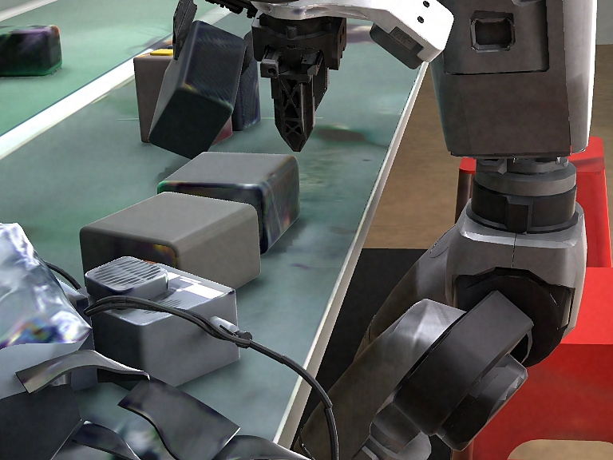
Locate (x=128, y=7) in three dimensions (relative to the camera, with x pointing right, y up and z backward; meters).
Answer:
(-0.360, 0.451, -2.327)

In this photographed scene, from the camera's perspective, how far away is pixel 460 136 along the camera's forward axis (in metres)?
0.918

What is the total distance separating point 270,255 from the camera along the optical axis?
874 mm

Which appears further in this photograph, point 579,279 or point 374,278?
point 374,278

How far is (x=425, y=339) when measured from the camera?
89.6 centimetres

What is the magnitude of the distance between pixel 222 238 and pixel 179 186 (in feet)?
0.363

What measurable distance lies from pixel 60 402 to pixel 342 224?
1.351 feet

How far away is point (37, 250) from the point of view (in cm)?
91.3

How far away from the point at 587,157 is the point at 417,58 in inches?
54.26

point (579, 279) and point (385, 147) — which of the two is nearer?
point (579, 279)

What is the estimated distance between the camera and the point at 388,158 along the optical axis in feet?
3.856

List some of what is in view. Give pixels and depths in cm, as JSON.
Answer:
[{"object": "dark grey curved strip", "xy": [184, 435], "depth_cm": 57.0}, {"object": "black cable", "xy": [325, 397], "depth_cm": 63.9}]

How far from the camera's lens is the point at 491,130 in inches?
35.71

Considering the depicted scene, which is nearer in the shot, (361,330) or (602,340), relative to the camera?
(602,340)

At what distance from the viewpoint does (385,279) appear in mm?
2857

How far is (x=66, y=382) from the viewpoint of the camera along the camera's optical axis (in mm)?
605

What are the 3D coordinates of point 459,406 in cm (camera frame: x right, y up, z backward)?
(11.8, -13.7, -88.9)

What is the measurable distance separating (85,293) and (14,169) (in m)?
0.498
